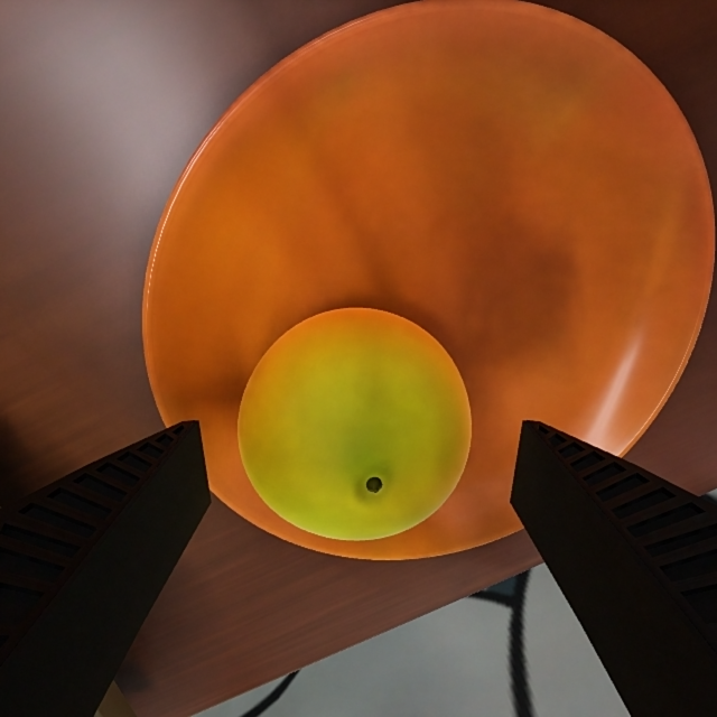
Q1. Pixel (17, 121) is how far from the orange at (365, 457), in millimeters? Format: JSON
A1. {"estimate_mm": 134}

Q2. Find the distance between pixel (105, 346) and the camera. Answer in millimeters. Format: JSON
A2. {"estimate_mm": 141}

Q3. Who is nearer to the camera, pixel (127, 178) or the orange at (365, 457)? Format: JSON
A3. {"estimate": "orange at (365, 457)"}

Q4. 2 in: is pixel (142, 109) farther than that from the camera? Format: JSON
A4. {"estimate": true}

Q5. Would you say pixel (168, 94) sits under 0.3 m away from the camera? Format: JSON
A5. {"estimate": true}

